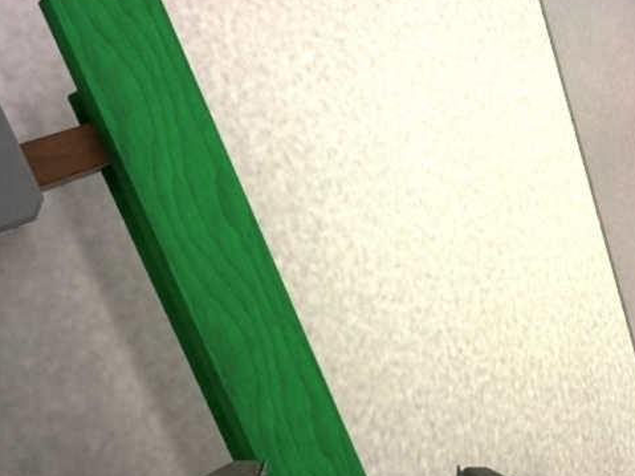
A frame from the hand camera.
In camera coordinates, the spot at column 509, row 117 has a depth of 37 centimeters.
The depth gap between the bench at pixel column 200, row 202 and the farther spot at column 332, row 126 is 11 centimeters.
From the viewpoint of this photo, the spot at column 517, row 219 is 36 centimeters away.
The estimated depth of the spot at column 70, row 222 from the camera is 22 centimeters.
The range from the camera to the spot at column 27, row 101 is 22 centimeters.
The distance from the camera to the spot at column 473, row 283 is 33 centimeters.
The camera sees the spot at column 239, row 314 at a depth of 19 centimeters.
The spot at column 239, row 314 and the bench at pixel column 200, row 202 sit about 3 centimeters from each other.
